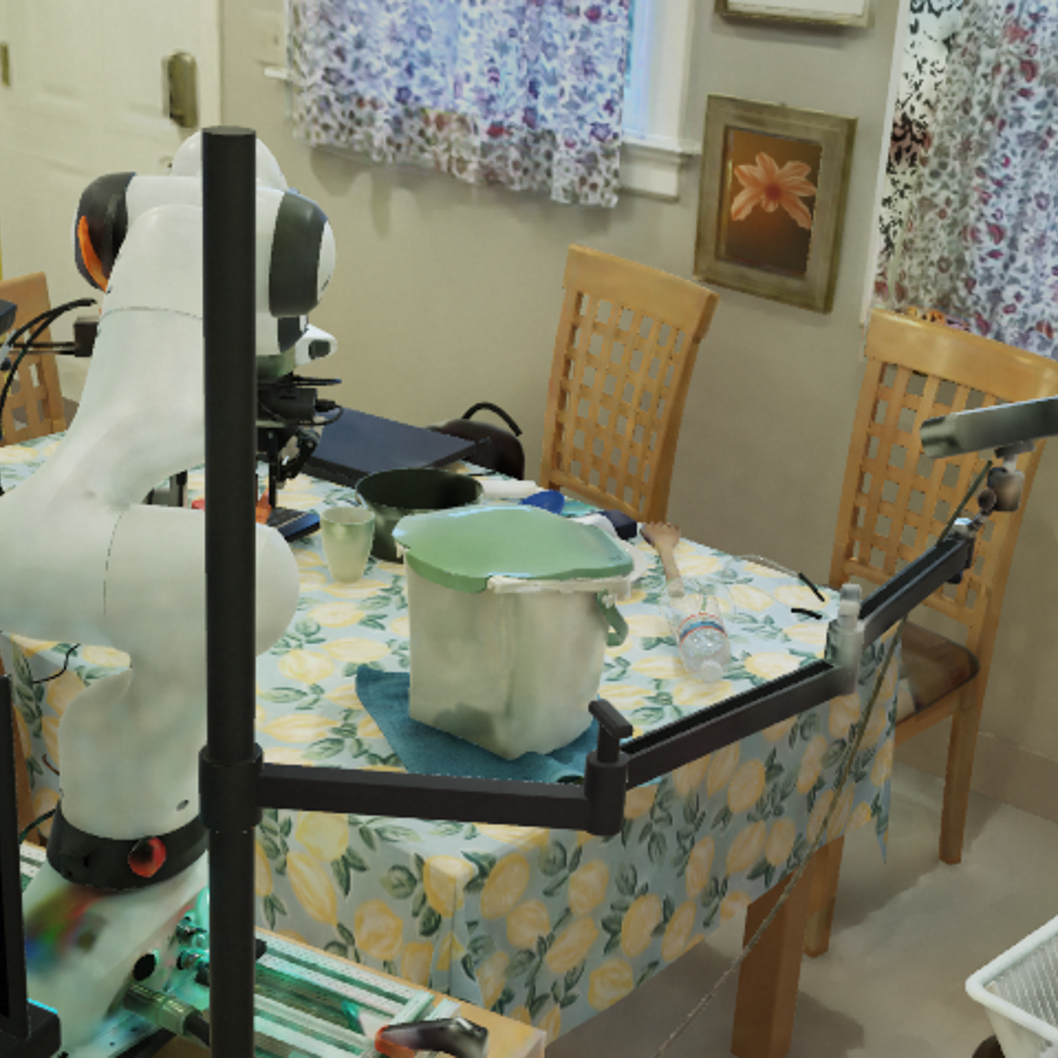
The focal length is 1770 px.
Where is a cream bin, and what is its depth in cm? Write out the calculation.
Position in the image: (514, 655)
Edges: (409, 639), (625, 620)
Span in the image = √((625 − 409)² + (639 − 620)²) = 217 px
Real span ≈ 25.1 cm
Depth = focal length × real span / span in the image = 1770 × 25.1 / 217 = 204.7 cm
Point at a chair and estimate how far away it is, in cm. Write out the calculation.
Position in the image: (594, 281)
Edges: (588, 500), (646, 266)
Span in the image = √((646 − 588)² + (500 − 266)²) = 241 px
Real span ≈ 47.2 cm
Depth = focal length × real span / span in the image = 1770 × 47.2 / 241 = 346.7 cm
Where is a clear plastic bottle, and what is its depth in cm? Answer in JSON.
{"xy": [708, 642], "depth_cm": 219.0}
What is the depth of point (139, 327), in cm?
132.2
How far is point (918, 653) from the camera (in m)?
3.011
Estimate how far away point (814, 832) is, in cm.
241.8
